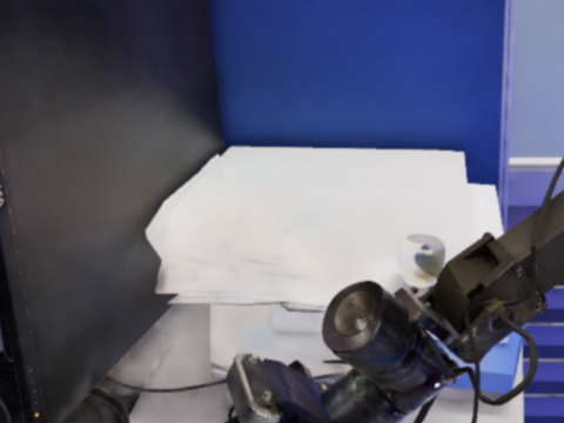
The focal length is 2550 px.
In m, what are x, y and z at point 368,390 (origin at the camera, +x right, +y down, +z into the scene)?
(0.067, 0.140, 1.986)

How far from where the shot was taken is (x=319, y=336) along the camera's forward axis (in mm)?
2410

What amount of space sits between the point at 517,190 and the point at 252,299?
0.41m

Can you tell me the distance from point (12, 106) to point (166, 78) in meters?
0.25

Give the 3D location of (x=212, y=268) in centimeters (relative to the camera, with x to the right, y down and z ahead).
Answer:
(-6.5, 5.3, 235.8)

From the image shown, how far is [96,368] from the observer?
2399mm

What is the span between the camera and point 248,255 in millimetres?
2373

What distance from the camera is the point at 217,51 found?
8.101 ft

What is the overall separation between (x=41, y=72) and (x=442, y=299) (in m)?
0.43

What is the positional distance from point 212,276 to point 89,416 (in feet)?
0.60

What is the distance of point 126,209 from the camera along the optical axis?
2.38m

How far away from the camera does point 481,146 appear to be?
2.52 meters

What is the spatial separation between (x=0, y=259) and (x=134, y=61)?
0.24 meters

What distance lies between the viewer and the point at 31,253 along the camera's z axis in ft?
7.37

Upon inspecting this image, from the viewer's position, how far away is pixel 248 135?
8.286 feet

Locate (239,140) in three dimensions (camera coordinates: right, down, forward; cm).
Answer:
(-4.2, -7.0, 252.9)

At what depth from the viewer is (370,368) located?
1.95 m
